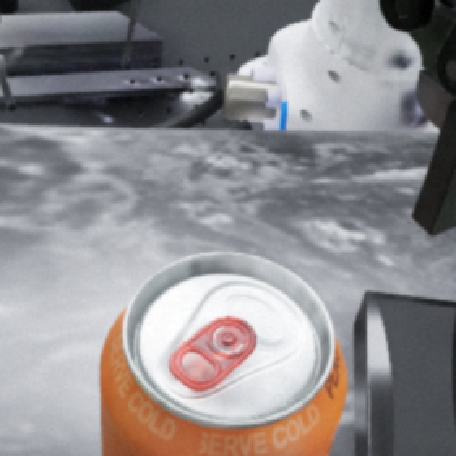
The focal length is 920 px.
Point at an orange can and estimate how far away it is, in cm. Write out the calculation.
Pixel: (215, 344)
Edges: (100, 441), (332, 441)
Apparent span = 332 - 100 = 232 px
Real span: about 6.2 cm
Distance from the camera = focal length * real span / apparent span = 920 * 6.2 / 232 = 24.6 cm
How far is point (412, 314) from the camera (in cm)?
40.6
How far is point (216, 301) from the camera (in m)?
0.25
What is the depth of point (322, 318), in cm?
24.2
